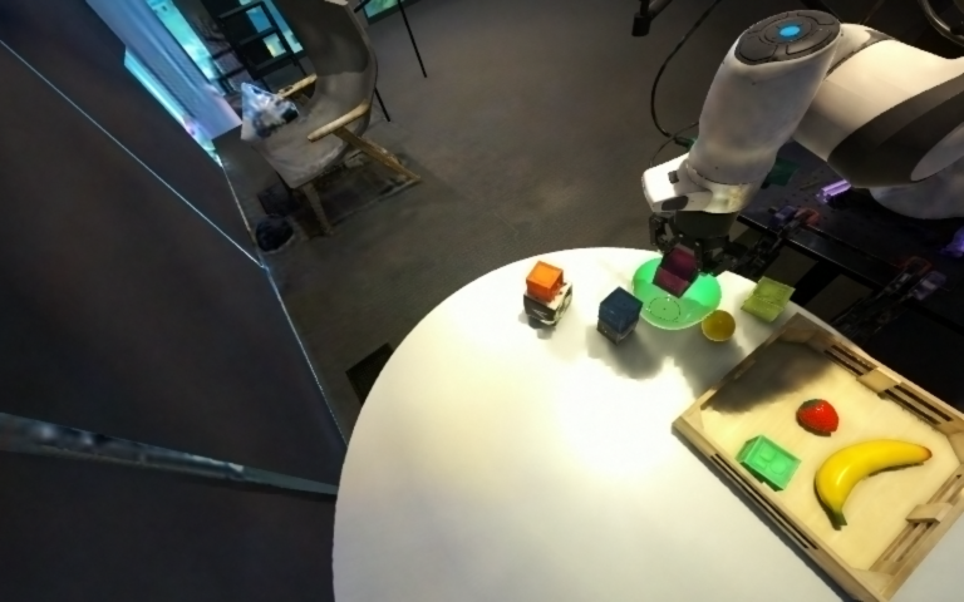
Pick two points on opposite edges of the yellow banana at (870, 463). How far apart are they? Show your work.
Actual size ≈ 15.2 cm
Edge pixels: (823, 502), (901, 440)
Size in pixels = sqrt((901 - 823)^2 + (502 - 440)^2) = 100 px
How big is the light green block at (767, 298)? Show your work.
Actual size ≈ 7.3 cm
Edge pixels: (757, 317), (777, 282)
Size in pixels = sqrt((777 - 757)^2 + (317 - 282)^2) = 40 px
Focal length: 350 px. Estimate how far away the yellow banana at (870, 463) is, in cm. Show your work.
Depth = focal length * actual size / size in pixels = 350 * 15.2 / 100 = 53.2 cm
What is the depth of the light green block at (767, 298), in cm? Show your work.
Depth = focal length * actual size / size in pixels = 350 * 7.3 / 40 = 63.9 cm
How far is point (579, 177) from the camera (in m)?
2.077
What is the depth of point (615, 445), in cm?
60.3
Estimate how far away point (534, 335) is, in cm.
74.7
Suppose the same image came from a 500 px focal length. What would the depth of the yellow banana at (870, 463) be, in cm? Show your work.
Depth = focal length * actual size / size in pixels = 500 * 15.2 / 100 = 76.0 cm
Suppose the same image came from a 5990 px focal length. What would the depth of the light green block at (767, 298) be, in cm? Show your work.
Depth = focal length * actual size / size in pixels = 5990 * 7.3 / 40 = 1093.2 cm
